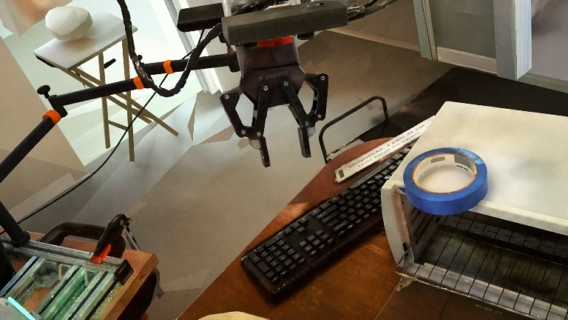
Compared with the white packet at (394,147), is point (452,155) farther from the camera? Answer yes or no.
No.
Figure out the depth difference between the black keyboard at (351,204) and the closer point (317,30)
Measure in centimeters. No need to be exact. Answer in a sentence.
From the camera, the black keyboard at (351,204) is more distant than point (317,30) by 46cm.
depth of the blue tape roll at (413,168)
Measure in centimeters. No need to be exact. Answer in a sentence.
In camera coordinates, the blue tape roll at (413,168) has a depth of 76cm.
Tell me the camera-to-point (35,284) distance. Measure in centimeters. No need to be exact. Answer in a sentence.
The distance between the lens and point (35,284) is 115cm.
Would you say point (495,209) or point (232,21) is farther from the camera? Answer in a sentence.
Comparing point (232,21) and point (495,209), the more distant object is point (495,209).
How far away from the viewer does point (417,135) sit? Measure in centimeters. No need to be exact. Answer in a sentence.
Along the camera's viewing axis, point (417,135) is 118cm out.
